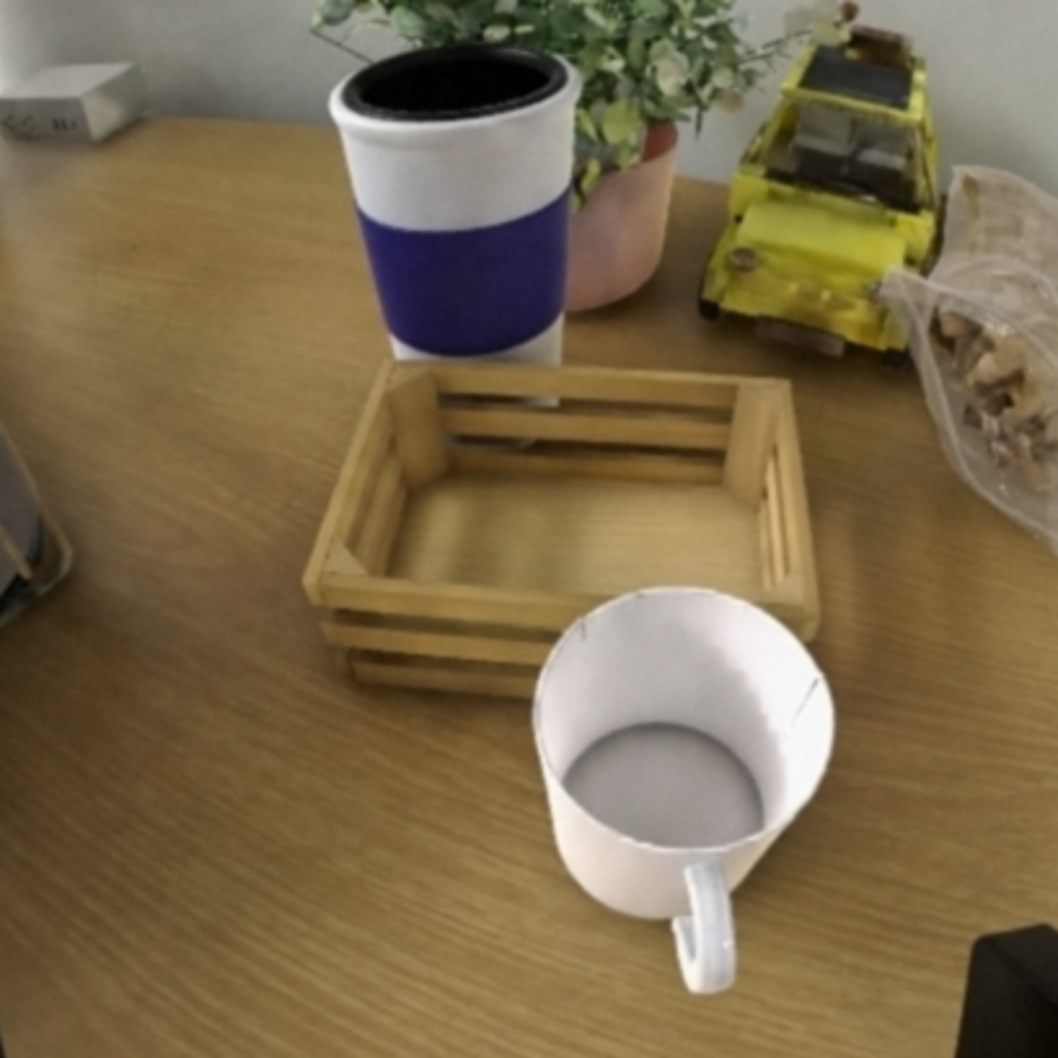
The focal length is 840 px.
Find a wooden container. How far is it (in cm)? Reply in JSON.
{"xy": [570, 547], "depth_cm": 32.9}
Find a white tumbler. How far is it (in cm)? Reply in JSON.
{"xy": [464, 135], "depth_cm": 24.6}
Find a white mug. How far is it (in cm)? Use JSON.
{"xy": [635, 821], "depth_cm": 24.6}
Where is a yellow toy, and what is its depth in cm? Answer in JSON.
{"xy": [810, 184], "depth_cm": 39.7}
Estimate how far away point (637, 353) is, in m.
0.418
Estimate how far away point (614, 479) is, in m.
0.354
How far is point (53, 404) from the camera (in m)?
0.402
